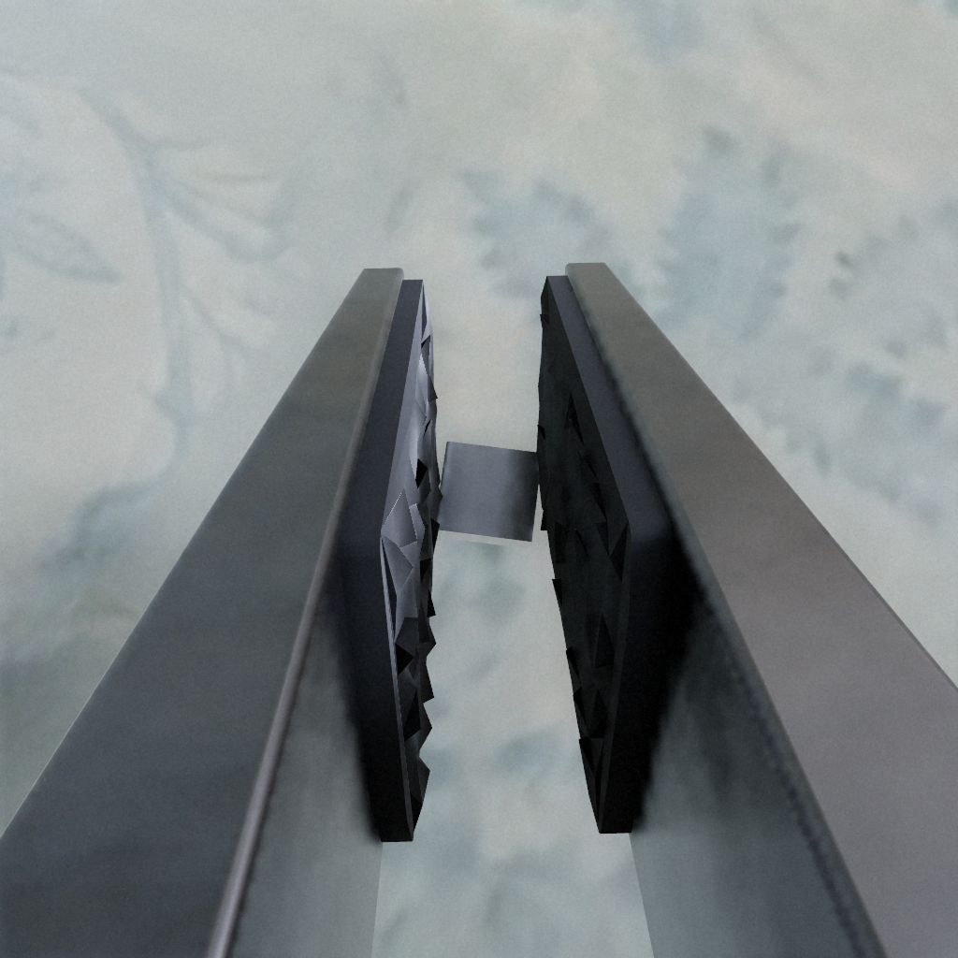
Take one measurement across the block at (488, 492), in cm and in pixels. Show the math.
Physical size ≈ 1.0 cm
Edges: (482, 542), (494, 447)
Size in the image = √((494 − 482)² + (542 − 447)²) = 96 px
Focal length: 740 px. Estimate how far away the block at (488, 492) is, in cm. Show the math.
Depth = focal length × physical size ÷ size in the image = 740 × 1.0 ÷ 96 = 7.7 cm
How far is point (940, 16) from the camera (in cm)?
13.9
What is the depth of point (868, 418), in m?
0.12
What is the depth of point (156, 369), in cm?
12.2
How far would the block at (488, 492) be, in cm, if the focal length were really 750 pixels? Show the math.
Depth = focal length × physical size ÷ size in the image = 750 × 1.0 ÷ 96 = 7.8 cm
